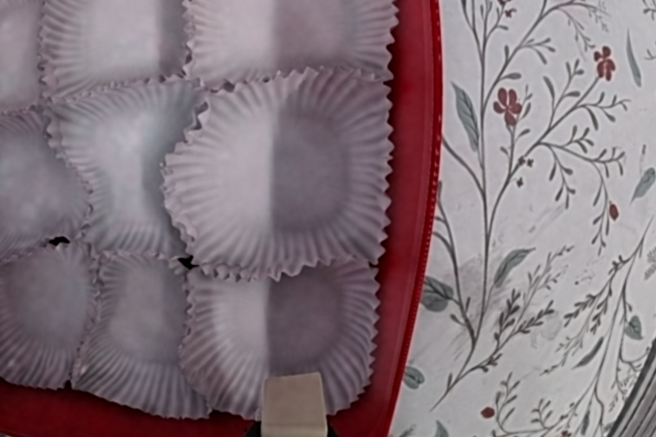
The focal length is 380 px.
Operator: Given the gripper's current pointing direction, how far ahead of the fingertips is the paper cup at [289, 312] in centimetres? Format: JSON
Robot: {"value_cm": 6.6}
